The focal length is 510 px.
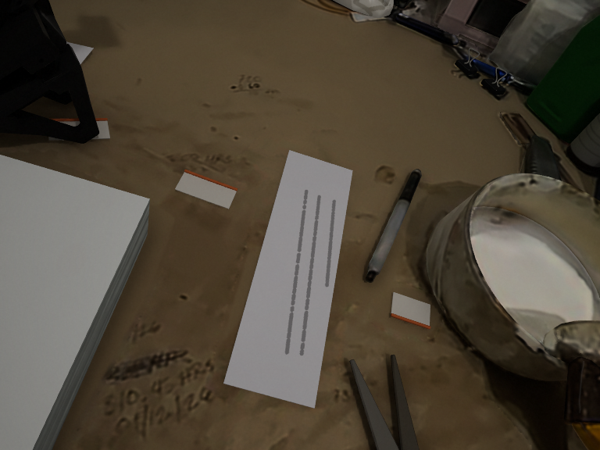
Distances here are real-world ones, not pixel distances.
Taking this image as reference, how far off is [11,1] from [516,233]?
38.0 centimetres

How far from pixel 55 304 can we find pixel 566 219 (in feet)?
1.217

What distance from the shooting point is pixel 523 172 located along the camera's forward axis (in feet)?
1.560

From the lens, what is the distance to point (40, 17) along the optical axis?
0.275m

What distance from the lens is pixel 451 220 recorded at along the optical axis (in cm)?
35.7

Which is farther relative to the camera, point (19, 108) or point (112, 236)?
point (19, 108)

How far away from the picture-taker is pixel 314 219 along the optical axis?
14.73 inches

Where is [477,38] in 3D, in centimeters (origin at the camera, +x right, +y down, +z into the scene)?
(21.2, -22.2, 60.9)

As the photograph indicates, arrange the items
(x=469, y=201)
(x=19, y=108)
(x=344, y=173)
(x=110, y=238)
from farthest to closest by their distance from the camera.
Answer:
(x=344, y=173)
(x=469, y=201)
(x=19, y=108)
(x=110, y=238)

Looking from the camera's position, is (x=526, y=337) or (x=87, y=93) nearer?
(x=526, y=337)

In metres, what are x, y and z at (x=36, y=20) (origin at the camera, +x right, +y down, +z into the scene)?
(-0.137, -0.106, 0.265)

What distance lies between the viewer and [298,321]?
320mm

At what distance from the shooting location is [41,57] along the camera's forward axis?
10.44 inches

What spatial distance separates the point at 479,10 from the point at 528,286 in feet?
1.179

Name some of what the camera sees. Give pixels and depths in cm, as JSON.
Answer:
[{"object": "scissors", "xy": [378, 424], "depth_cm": 28.6}, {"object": "marker", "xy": [393, 229], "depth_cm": 37.9}, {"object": "small orange-edged strip", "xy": [187, 184], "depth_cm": 36.2}, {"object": "dark blue pen", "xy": [419, 26], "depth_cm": 59.1}, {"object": "long white paper strip", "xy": [287, 263], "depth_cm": 34.4}, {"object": "craft knife", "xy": [545, 158], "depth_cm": 49.2}]

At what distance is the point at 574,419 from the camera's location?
0.866 feet

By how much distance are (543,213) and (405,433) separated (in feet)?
0.750

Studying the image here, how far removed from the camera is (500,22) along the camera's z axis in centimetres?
59.3
